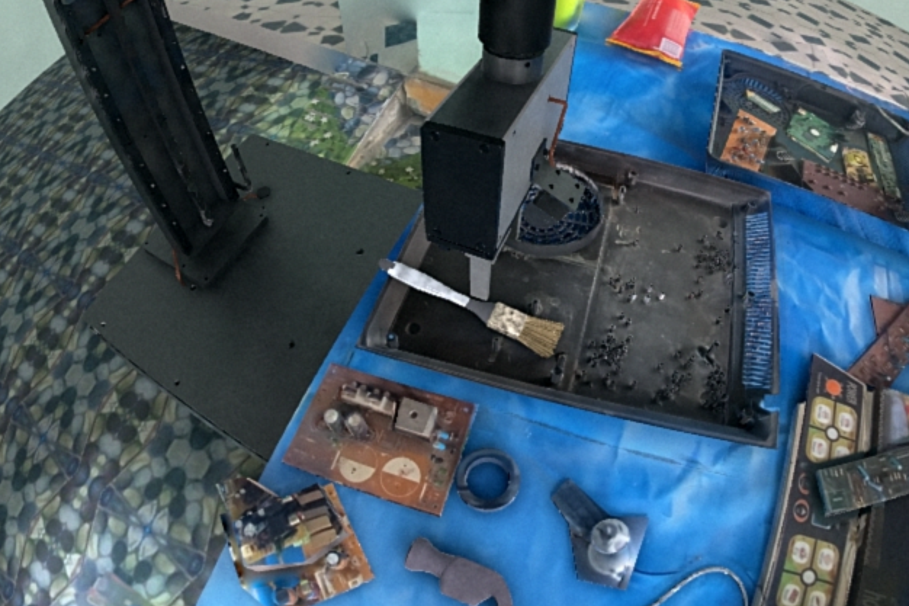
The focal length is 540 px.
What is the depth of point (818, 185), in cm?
61.9
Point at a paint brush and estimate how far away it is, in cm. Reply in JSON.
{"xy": [536, 334], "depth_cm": 46.0}
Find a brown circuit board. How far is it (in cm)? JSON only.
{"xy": [323, 551], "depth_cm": 35.2}
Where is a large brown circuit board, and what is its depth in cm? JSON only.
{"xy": [350, 404], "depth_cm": 43.8}
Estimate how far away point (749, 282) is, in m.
0.50
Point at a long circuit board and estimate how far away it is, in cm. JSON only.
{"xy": [908, 465], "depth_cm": 37.6}
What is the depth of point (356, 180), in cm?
93.4
